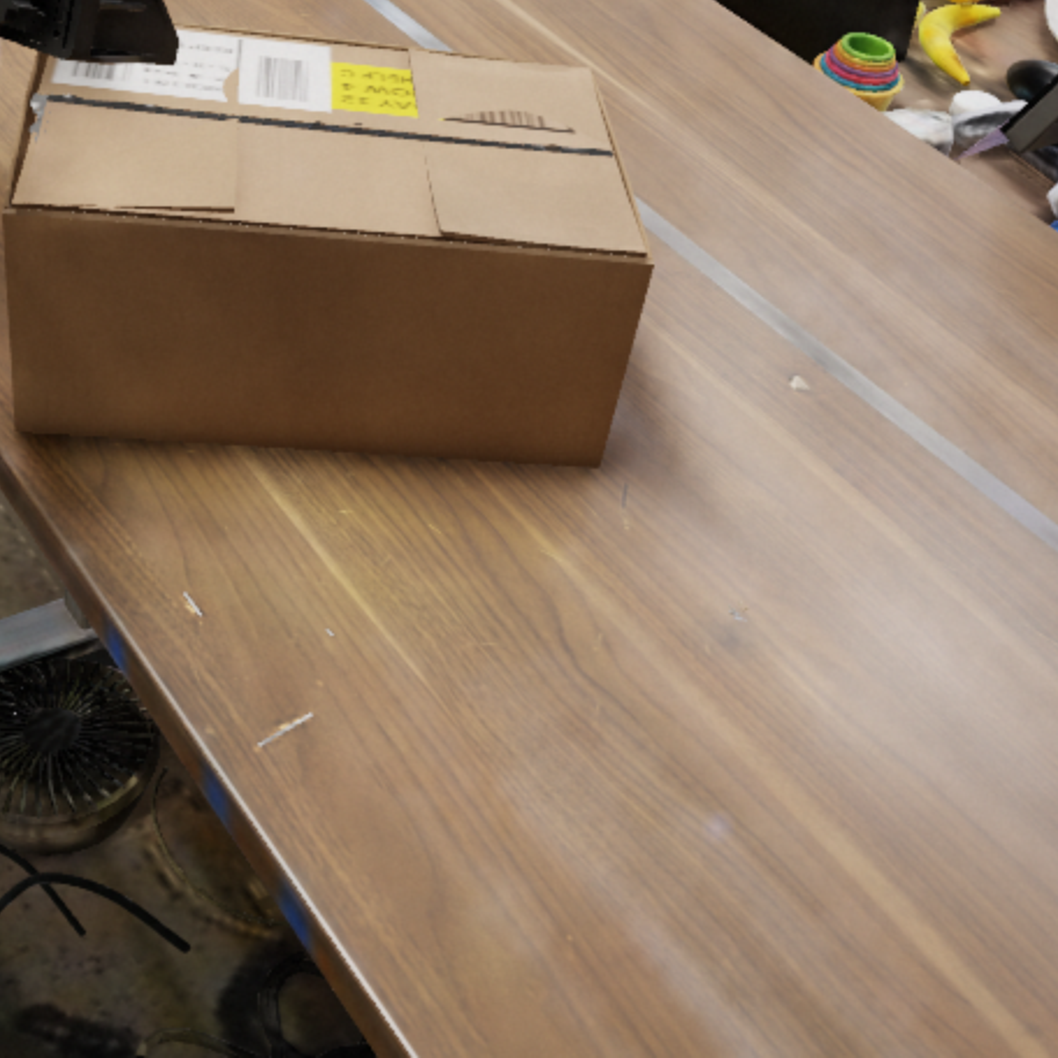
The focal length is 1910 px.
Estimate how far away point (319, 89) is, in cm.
103.8
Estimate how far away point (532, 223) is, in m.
0.95
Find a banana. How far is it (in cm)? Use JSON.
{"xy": [940, 33], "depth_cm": 192.1}
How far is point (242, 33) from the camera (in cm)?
108.2
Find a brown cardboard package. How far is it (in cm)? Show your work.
Location: (372, 293)
Endpoints: (2, 221), (653, 261)
Size in pixels = √((653 − 2)² + (261 − 221)²) = 652 px
Actual size ≈ 31.4 cm
Distance from the camera = focal length × actual size ÷ size in pixels = 1910 × 31.4 ÷ 652 = 92.0 cm
